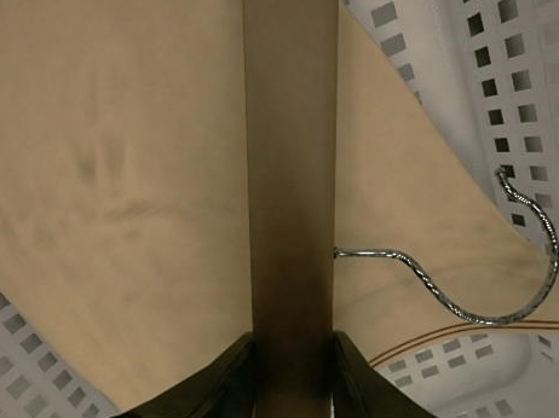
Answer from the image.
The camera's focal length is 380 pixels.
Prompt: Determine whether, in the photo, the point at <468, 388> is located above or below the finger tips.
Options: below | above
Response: below

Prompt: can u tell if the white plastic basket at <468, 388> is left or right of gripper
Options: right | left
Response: right

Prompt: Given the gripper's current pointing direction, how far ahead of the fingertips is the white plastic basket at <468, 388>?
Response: 0.4 in

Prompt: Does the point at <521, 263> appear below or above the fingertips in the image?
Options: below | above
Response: above

